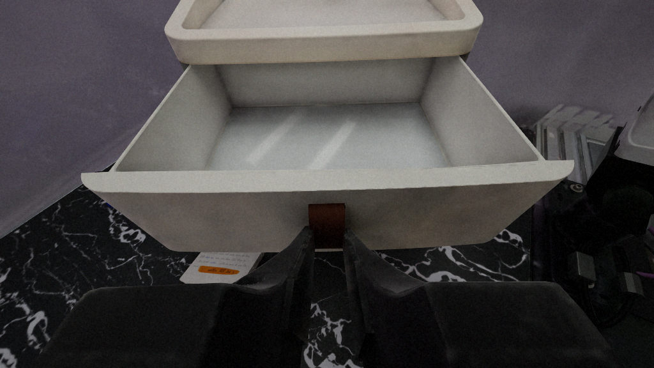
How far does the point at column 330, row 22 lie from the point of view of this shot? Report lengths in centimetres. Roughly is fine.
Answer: Maybe 24 cm.
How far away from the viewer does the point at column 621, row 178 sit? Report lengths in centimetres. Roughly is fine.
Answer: Approximately 25 cm.
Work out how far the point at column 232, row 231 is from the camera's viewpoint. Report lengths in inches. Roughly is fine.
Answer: It's about 6 in away.
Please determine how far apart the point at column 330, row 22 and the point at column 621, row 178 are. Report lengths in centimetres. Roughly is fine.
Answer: Around 34 cm.
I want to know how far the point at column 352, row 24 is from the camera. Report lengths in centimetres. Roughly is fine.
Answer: 23 cm.
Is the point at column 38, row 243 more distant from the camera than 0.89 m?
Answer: No
